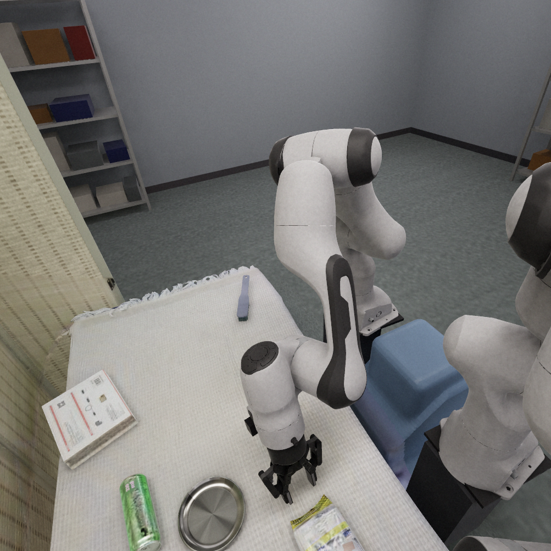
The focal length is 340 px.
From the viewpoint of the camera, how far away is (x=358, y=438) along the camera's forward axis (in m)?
0.815

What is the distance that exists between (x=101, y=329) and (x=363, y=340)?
901 millimetres

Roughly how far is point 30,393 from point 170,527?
0.937 m

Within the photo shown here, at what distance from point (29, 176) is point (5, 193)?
0.290 feet

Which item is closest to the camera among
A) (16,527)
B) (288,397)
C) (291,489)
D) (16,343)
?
(288,397)

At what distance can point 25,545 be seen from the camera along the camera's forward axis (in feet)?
2.777

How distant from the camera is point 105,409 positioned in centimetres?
87.7

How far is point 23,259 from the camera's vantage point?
1.170 meters

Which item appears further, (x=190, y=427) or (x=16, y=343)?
(x=16, y=343)

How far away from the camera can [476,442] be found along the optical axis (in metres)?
0.657

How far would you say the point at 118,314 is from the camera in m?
1.239

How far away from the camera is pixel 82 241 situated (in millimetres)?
1235

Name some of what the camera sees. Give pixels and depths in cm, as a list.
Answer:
- green can (138, 488): 71.3 cm
- grey brush (242, 317): 115.3 cm
- round silver container (216, 514): 71.0 cm

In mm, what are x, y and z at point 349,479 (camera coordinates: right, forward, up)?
(162, 746, -449)

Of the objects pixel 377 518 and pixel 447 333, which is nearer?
pixel 447 333

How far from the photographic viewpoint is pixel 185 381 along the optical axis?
38.72 inches

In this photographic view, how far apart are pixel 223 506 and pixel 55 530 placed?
1.155 ft

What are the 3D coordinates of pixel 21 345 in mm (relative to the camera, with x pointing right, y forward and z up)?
(-983, 1319, -270)
